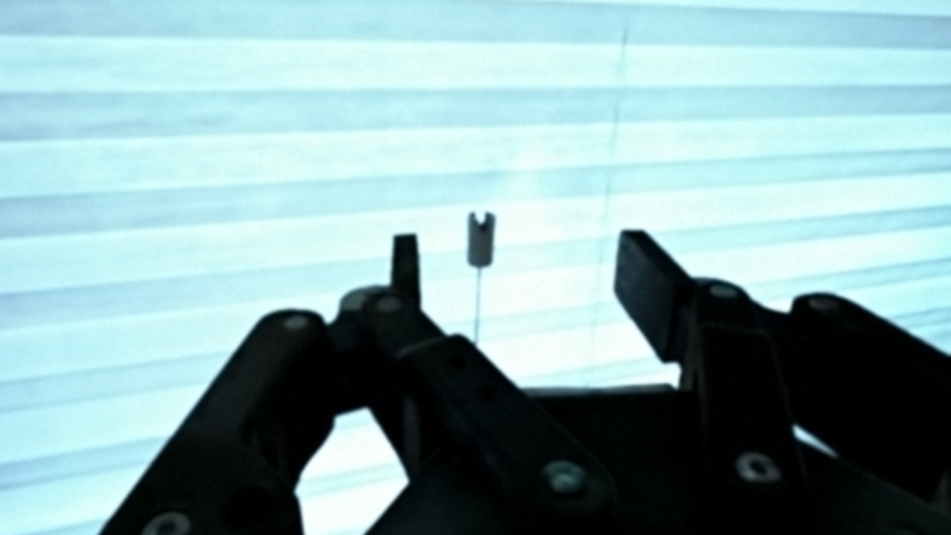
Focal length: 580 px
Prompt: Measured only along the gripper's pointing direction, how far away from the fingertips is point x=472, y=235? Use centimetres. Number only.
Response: 6.9

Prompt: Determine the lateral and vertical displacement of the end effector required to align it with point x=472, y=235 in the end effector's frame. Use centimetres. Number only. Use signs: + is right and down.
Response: [-0.4, 2.3]

